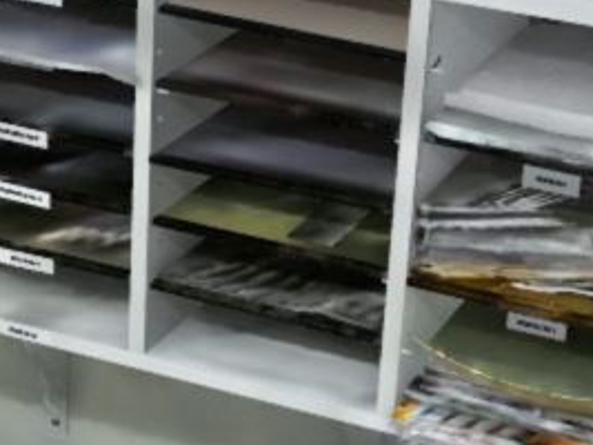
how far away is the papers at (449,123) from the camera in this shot around 1.5 meters
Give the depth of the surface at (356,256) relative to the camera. around 1.6 meters
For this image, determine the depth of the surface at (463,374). around 1.6 meters
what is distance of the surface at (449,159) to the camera around 1.6 meters
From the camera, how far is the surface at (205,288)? around 1.7 meters
